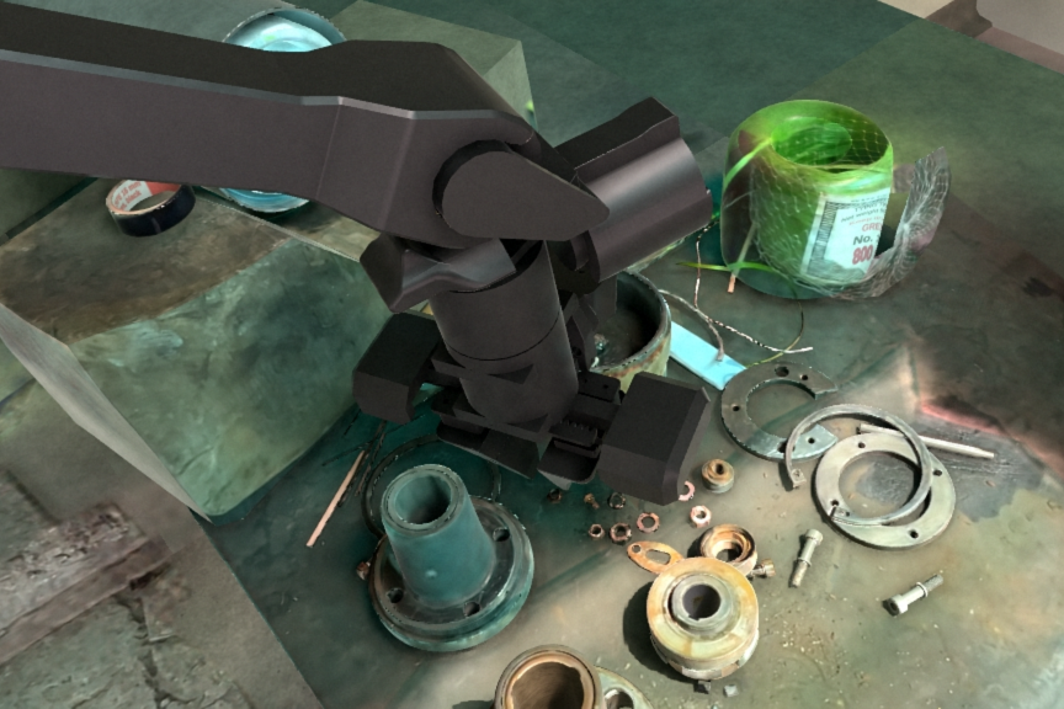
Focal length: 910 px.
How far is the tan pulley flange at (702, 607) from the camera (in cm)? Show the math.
True span ≈ 6.2 cm
Edge pixels: (702, 557), (702, 679)
Apparent span = 679 - 557 = 122 px
Distance = focal length × true span / apparent span = 910 × 6.2 / 122 = 46.2 cm
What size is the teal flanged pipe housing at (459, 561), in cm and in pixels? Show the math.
True span ≈ 9.2 cm
Edge pixels: (376, 547), (533, 575)
Apparent span = √((533 - 376)² + (575 - 547)²) = 159 px
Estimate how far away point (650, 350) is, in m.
0.542
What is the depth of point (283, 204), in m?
0.616
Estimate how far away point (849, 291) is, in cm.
66.4
